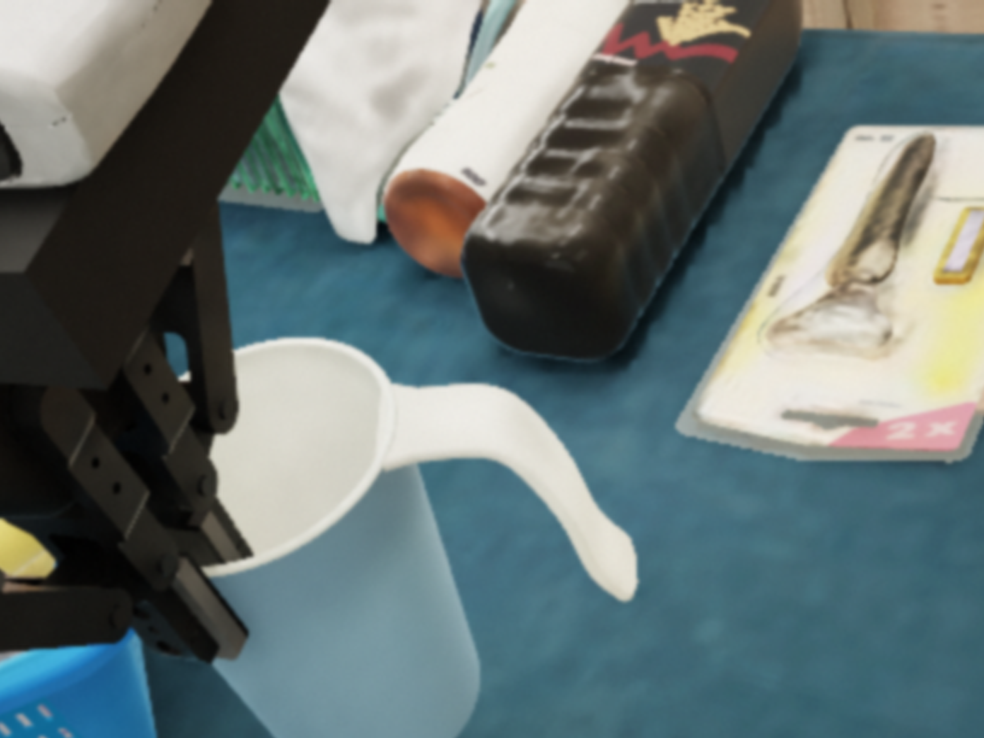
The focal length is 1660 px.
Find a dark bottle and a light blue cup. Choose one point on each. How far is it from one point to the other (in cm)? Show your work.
Dark bottle: pixel (635, 148), depth ~ 66.9 cm
Light blue cup: pixel (321, 498), depth ~ 47.1 cm
Offset in the image plane ~ 18.3 cm
Depth offset = 66.9 - 47.1 = 19.8 cm
Total distance = sqrt(offset in the image plane**2 + depth offset**2) = sqrt(18.3**2 + 19.8**2) = 27.0 cm
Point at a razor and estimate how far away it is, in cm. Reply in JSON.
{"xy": [968, 256], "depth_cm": 63.1}
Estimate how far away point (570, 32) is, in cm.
76.4
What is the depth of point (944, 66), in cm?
74.7
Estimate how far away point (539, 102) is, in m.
0.741
